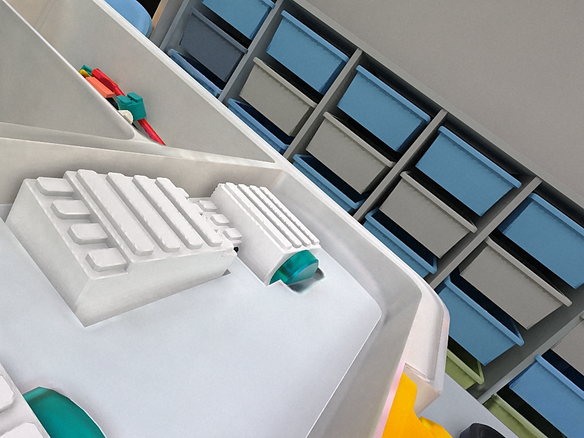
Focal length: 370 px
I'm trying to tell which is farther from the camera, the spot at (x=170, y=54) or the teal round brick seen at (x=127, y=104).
the spot at (x=170, y=54)

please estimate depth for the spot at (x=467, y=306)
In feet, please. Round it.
4 ft

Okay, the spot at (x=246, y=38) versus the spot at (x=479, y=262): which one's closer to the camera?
the spot at (x=479, y=262)

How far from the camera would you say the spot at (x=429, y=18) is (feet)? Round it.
5 ft

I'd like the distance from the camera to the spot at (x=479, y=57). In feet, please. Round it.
5 ft

